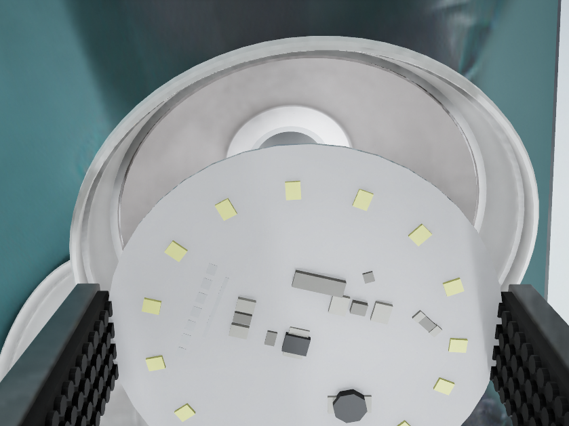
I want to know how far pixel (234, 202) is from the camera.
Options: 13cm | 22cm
13cm
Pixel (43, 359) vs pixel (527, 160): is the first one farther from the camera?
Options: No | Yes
No
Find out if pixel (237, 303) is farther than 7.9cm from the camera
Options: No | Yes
Yes
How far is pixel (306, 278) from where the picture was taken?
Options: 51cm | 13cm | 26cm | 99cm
13cm
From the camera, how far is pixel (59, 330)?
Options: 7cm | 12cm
12cm
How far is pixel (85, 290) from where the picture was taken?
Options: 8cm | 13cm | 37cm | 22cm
13cm
